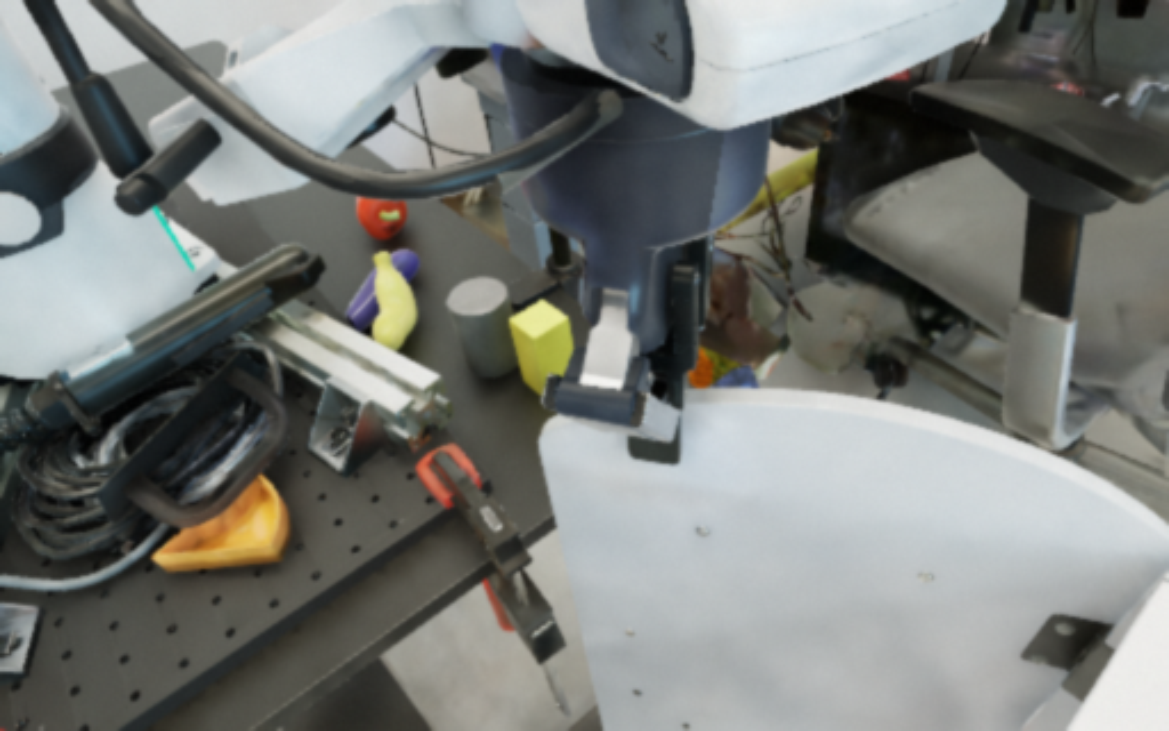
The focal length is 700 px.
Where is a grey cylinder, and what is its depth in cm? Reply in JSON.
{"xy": [476, 314], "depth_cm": 48.0}
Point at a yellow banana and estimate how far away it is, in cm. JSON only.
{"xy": [393, 284], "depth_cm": 56.3}
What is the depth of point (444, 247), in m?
0.66
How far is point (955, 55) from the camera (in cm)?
144.7
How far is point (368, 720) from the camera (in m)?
0.56
